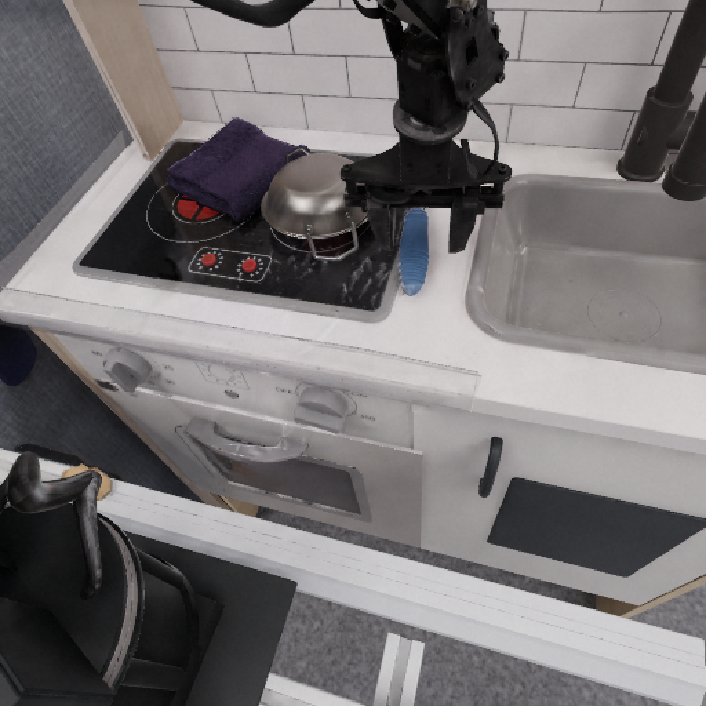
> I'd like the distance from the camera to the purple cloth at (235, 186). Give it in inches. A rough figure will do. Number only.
18
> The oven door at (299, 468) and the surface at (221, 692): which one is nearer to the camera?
surface at (221, 692)
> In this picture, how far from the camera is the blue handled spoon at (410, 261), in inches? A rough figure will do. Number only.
15
